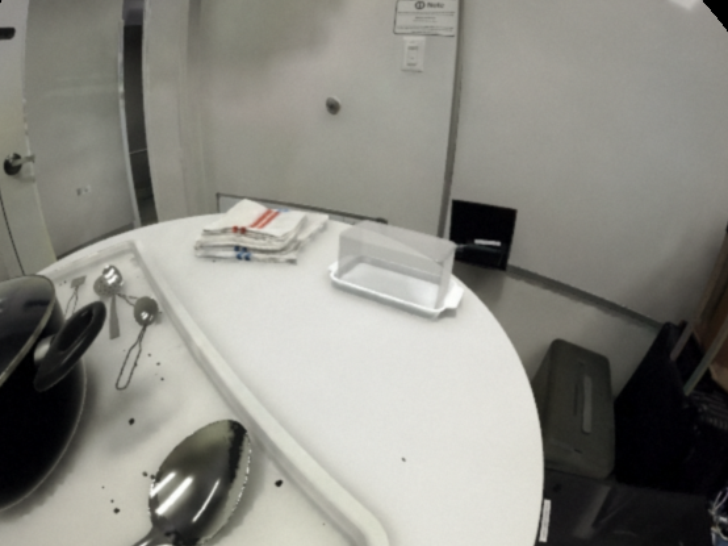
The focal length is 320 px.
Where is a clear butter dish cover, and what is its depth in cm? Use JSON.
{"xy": [411, 254], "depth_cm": 35.3}
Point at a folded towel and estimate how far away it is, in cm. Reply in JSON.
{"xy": [264, 232], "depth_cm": 46.0}
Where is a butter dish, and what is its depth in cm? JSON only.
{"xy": [410, 308], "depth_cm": 38.2}
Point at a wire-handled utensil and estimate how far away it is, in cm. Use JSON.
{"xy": [111, 280], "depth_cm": 39.9}
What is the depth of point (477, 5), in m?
0.562
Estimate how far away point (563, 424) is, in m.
0.619
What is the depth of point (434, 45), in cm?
70.3
